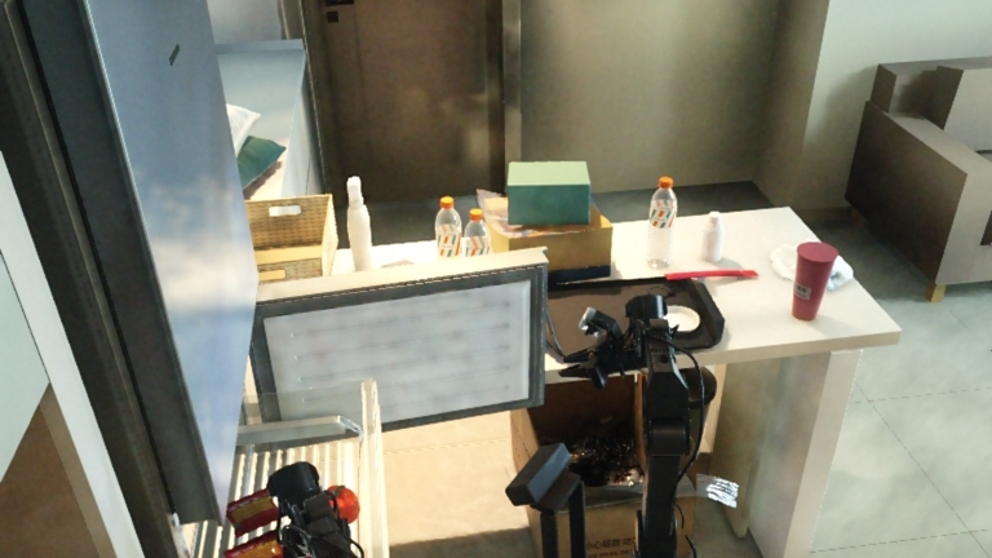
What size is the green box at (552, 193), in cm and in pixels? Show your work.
Real span ≈ 20.3 cm
Endpoints: (507, 193), (590, 193)
Apparent span = 590 - 507 = 83 px
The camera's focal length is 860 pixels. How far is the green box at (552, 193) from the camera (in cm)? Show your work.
Depth = focal length × real span / apparent span = 860 × 20.3 / 83 = 210.3 cm
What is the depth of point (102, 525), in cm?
94.4
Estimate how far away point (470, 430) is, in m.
2.963
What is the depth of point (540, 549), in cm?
243.6
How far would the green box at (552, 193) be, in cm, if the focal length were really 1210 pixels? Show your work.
Depth = focal length × real span / apparent span = 1210 × 20.3 / 83 = 295.9 cm
